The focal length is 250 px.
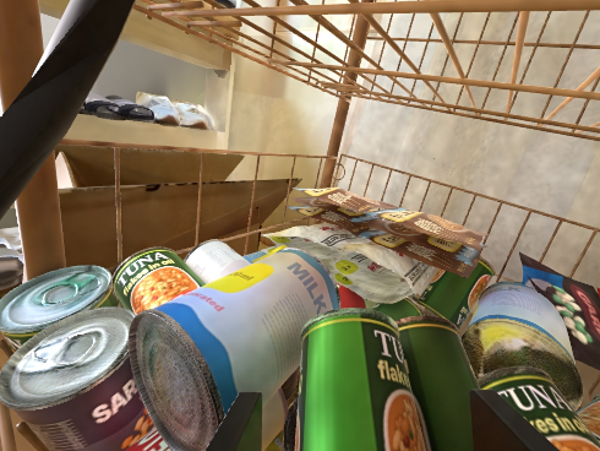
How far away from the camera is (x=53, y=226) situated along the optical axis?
0.620ft

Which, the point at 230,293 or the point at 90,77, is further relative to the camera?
the point at 230,293

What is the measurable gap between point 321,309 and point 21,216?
0.198m

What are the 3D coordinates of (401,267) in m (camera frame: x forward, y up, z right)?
(0.218, -0.037, 0.094)

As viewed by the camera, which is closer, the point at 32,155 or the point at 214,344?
the point at 32,155

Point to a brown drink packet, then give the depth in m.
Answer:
(419, 238), 0.236 m

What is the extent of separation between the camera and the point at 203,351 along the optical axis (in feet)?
0.360

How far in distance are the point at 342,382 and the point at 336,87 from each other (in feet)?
1.012

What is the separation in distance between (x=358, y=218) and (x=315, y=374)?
198 millimetres

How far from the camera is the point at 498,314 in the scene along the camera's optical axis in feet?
0.619

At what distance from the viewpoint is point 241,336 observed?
0.398 feet

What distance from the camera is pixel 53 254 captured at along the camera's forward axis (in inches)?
7.70

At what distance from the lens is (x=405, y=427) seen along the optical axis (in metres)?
0.092

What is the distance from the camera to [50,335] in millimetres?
160

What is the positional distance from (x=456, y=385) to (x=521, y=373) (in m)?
0.048

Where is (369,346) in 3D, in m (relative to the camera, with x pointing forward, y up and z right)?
(0.110, -0.052, 0.032)

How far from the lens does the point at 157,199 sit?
393mm

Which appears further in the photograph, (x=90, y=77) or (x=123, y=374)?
(x=123, y=374)
